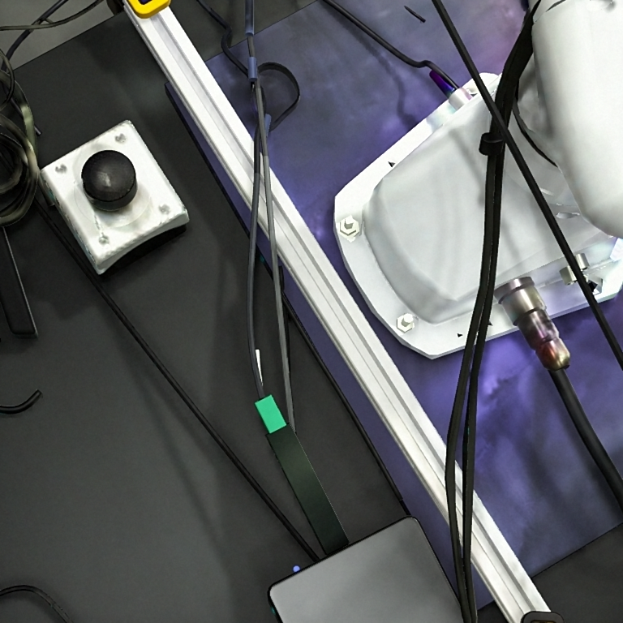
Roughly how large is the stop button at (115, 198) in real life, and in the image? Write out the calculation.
Real span ≈ 9.2 cm
Endpoints: (82, 145), (149, 252)
Apparent span = √((149 - 82)² + (252 - 145)²) = 126 px
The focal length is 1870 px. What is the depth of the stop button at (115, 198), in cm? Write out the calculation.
Depth = focal length × real span / apparent span = 1870 × 9.2 / 126 = 136.5 cm
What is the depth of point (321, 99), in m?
1.367
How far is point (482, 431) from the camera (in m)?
1.317
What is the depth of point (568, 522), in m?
1.304
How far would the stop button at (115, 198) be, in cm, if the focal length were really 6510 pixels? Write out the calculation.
Depth = focal length × real span / apparent span = 6510 × 9.2 / 126 = 475.3 cm
